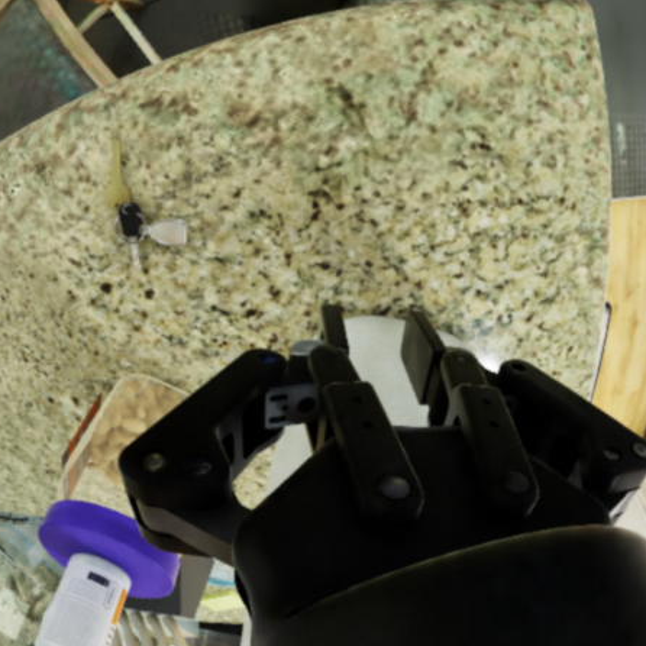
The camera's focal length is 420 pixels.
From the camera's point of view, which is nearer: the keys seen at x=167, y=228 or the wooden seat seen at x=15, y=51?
keys
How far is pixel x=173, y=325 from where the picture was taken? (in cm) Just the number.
34.6
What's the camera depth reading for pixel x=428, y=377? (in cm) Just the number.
13.9
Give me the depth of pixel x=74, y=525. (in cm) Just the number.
22.6
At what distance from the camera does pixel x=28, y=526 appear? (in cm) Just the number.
60.7
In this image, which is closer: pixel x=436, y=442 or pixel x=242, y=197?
pixel x=436, y=442
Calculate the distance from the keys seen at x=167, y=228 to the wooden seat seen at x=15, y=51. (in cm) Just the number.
58.7
